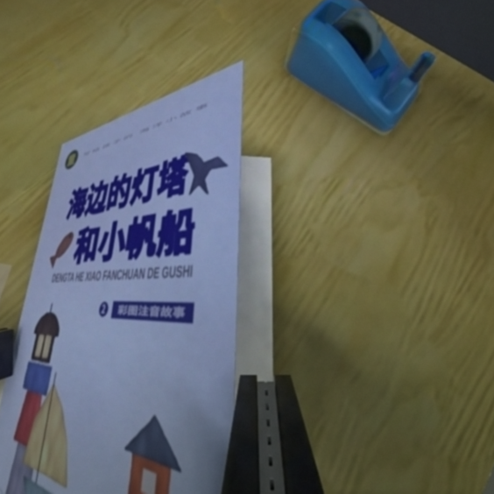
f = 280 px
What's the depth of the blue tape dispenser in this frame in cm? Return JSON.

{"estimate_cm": 20.2}

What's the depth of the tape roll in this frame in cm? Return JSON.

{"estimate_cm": 19.1}

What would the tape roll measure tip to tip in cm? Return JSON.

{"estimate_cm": 3.6}

